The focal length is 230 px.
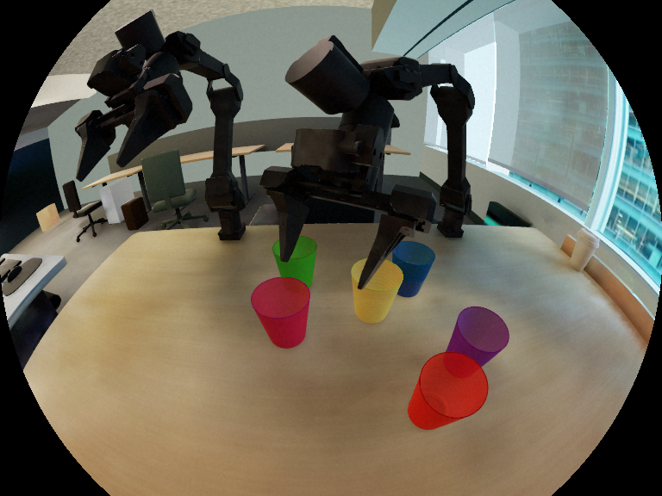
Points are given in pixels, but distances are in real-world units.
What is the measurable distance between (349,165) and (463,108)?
369mm

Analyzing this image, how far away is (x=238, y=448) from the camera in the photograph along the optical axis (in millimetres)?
170

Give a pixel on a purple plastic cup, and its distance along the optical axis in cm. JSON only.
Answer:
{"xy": [477, 322], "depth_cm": 26.1}

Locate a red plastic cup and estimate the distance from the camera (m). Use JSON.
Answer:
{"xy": [446, 386], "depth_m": 0.218}

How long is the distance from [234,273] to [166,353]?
220 millimetres

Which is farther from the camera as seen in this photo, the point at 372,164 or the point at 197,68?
the point at 197,68

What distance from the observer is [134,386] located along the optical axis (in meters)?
0.200

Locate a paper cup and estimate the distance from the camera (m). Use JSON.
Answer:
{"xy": [581, 260], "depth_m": 0.409}

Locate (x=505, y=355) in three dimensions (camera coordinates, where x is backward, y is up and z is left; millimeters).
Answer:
(-263, -172, -280)

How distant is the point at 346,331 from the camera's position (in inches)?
13.06

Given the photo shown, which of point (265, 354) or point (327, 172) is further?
point (265, 354)

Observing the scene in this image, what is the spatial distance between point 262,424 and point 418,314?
290 millimetres

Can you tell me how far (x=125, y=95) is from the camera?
14.4cm

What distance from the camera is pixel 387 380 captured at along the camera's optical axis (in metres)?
0.257

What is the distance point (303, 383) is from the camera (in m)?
0.254

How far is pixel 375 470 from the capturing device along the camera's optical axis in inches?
6.12

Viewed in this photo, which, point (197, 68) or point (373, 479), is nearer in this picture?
point (373, 479)

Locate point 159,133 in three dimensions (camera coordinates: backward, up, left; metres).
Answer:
(-0.179, 0.126, 0.188)

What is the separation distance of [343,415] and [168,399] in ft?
0.759

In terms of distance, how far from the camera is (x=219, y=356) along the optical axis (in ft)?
0.908
